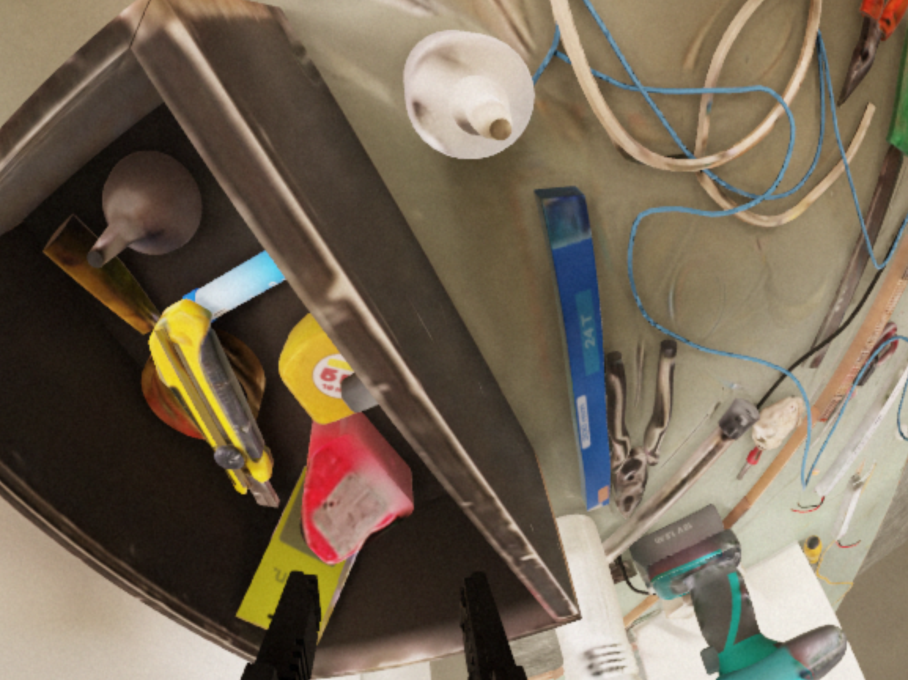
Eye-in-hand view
The estimated depth of the red grey wedge near 340,493 from the camera is 33.1cm.
From the end effector fingertips to the yellow utility knife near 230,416 it is 21.4cm.
Distance from the claw tips to the pliers near 627,496 is estimated at 39.9cm.
For the fingers to line up with the red grey wedge near 340,493, the hand should shift 3.6cm left.
